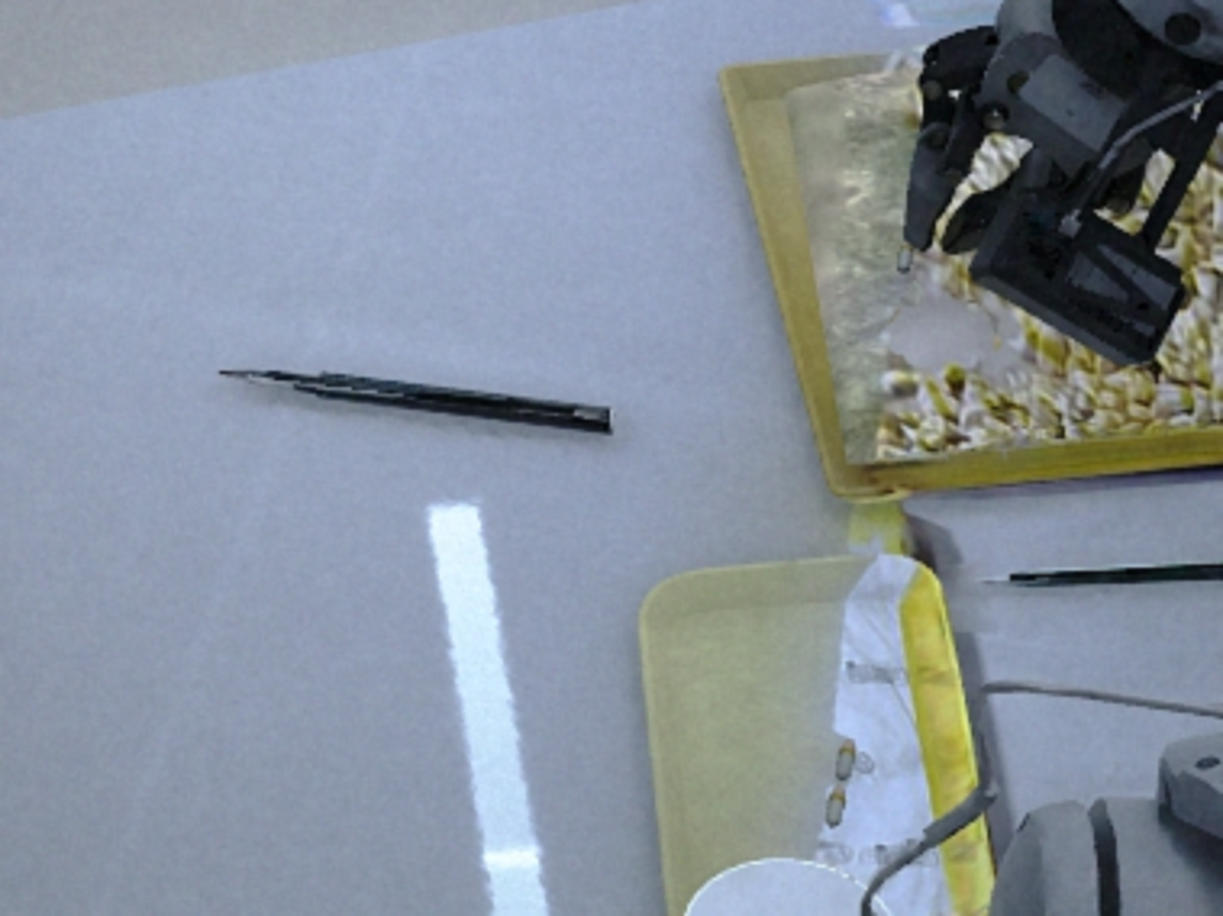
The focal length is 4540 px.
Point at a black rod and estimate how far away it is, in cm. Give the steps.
Pixel: (585, 424)
Endpoints: (220, 372), (612, 421)
Apparent size = sqrt((612 - 220)^2 + (421 - 372)^2) = 395 px
Physical size ≈ 14.6 cm
Depth = focal length * physical size / apparent size = 4540 * 14.6 / 395 = 167.8 cm
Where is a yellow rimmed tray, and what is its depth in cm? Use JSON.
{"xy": [756, 149], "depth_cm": 179.7}
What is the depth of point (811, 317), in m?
1.72
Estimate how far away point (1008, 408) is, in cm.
167.7
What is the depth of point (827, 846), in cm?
151.2
